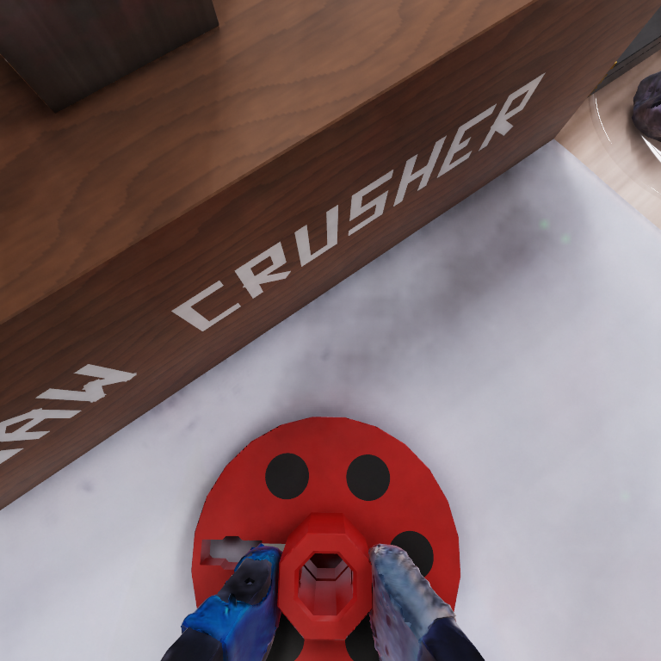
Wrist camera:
| point (438,373) depth (from camera) (centimeters) | 12.7 |
| depth at point (302,654) (centimeters) | 10.1 |
| distance camera to point (213,357) (centimeters) | 11.8 |
| dist point (292,453) to point (304,484) (centimeters) | 0.9 |
| point (292,453) range from camera (centimeters) | 11.2 |
| point (475,504) observed depth (centimeters) | 11.8 |
| camera-nearest of point (151,41) and point (304,484) | point (151,41) |
